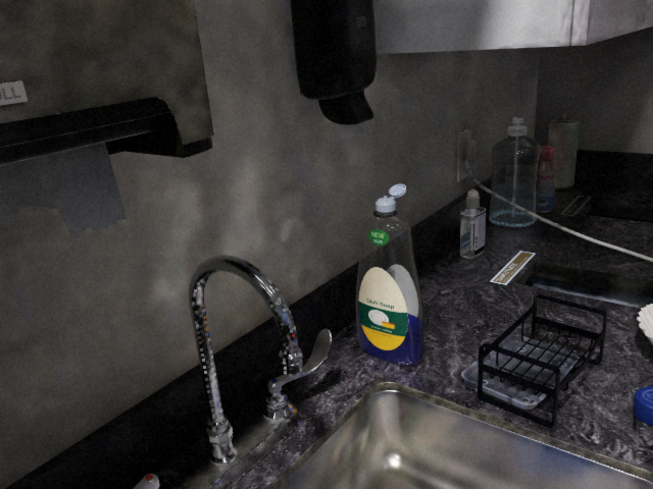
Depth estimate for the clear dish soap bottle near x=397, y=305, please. 83.0cm
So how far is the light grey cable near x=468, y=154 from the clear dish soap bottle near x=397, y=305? 61.8cm
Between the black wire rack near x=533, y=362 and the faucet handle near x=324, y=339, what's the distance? 27.3cm
